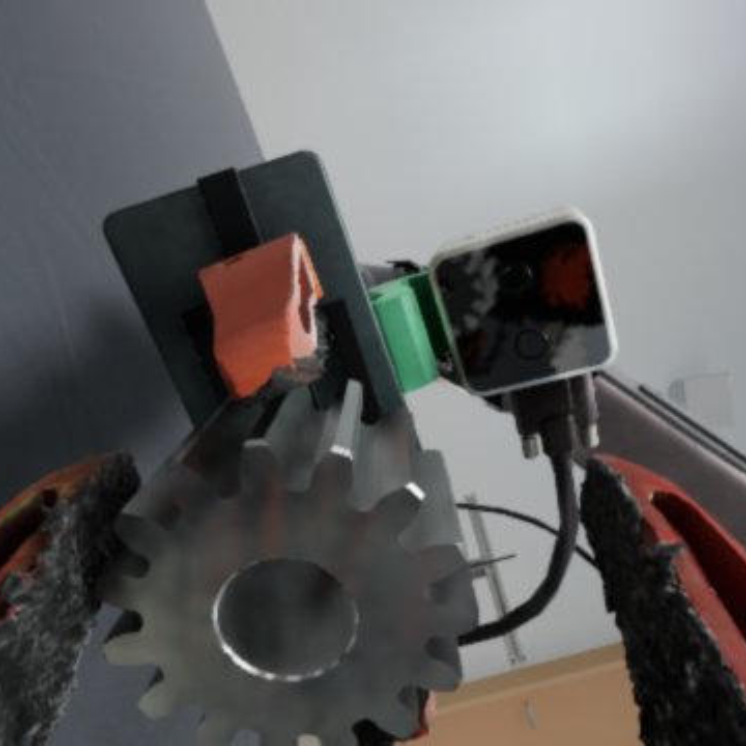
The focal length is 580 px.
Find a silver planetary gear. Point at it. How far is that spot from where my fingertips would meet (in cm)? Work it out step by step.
Where the fingertips would meet: at (365, 495), depth ≈ 8.3 cm
Silver planetary gear: at (287, 604), depth ≈ 7.8 cm
Ahead = object depth − fingertip depth = 7.8 − 8.3 = -0.5 cm
Right of the fingertips ≈ -1.0 cm
Down from the fingertips ≈ 1.3 cm
Distance = √(ahead² + right² + down²) = √((-0.5)² + (-1.0)² + 1.3²) = 1.7 cm
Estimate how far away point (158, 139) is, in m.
0.495
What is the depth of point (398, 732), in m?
0.068
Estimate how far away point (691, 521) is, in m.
0.068
